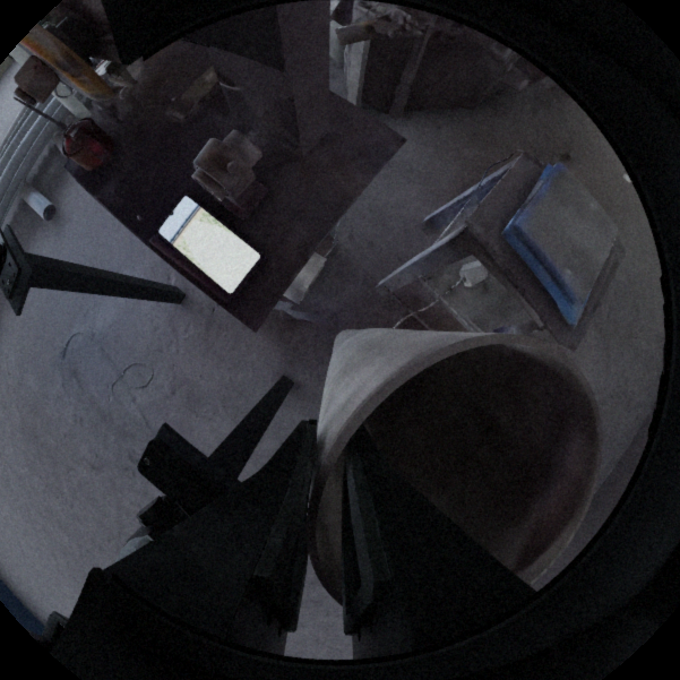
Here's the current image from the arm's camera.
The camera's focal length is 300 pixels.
I'd like the distance from the camera to the mobile phone at pixel (189, 235).
[A] 370 mm
[B] 223 mm
[A] 370 mm
What distance is there between the red oil can at pixel (89, 148) and the flat blue box at pixel (550, 244)?
[A] 735 mm
[B] 1134 mm
[C] 309 mm
[D] 476 mm
[A] 735 mm
Find how much deeper the flat blue box at pixel (550, 244) is than the red oil can at pixel (89, 148) in this image.
[A] 76 mm
[B] 126 mm
[C] 212 mm
[D] 45 mm
[B] 126 mm
Guess how far the surface at (292, 62) is from the lens.
[A] 193 mm
[B] 118 mm
[A] 193 mm
